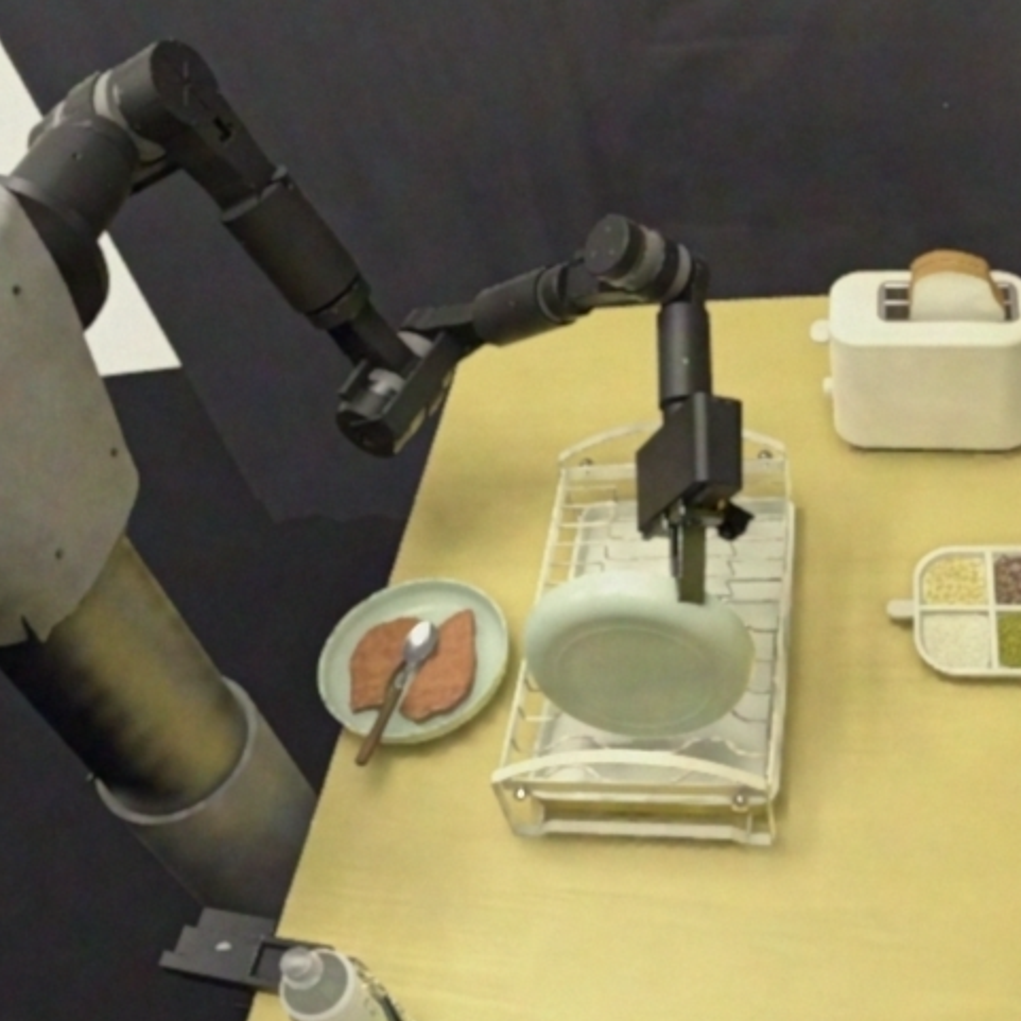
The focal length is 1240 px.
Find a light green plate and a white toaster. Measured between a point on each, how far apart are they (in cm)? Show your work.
Light green plate: pixel (574, 648), depth ≈ 101.9 cm
White toaster: pixel (971, 374), depth ≈ 112.9 cm
Difference across the image ≈ 52.4 cm
Depth difference = 112.9 - 101.9 = 11.0 cm
Total distance = √(difference across the image² + depth difference²) = √(52.4² + 11.0²) = 53.5 cm
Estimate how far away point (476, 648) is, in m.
1.29
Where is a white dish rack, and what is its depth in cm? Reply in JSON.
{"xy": [754, 788], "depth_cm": 98.8}
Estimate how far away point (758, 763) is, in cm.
107.9
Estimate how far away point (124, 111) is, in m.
1.05
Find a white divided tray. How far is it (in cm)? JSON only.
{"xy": [1013, 593], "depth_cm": 107.6}
